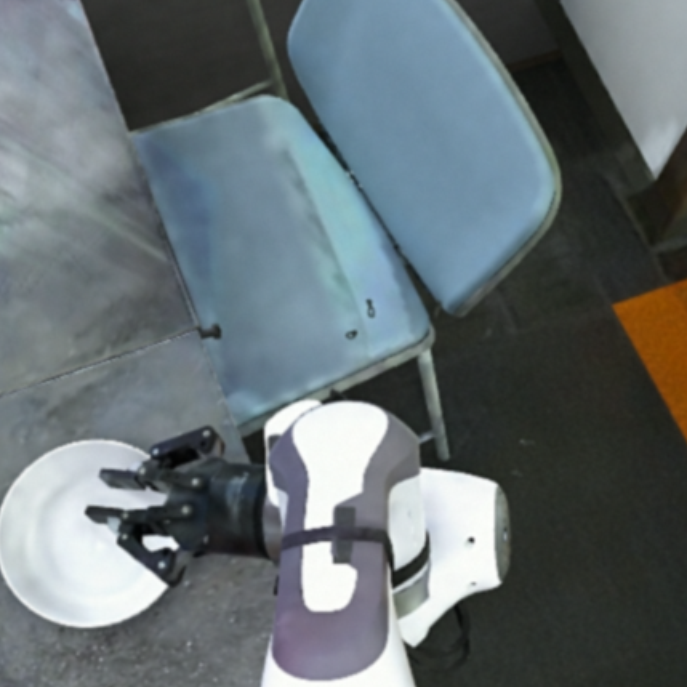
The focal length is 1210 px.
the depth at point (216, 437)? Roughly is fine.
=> roughly 3 feet
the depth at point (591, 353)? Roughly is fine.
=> roughly 8 feet
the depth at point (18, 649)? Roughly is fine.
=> roughly 4 feet
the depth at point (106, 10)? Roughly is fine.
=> roughly 8 feet
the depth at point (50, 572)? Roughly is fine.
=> roughly 4 feet
